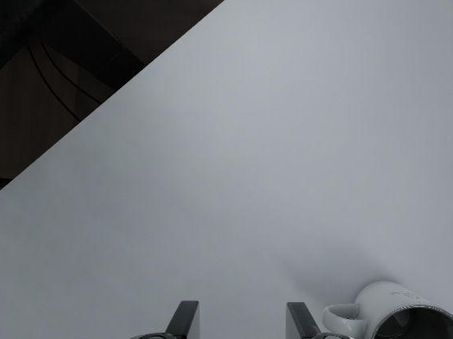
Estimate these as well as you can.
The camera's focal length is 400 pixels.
left-right and up-down from the tool axis to pixel [133, 154]: 13 cm to the left / 9 cm up
side offset from the fingertips to pixel [345, 236]: 12 cm to the right
estimated depth of pixel [133, 154]: 49 cm
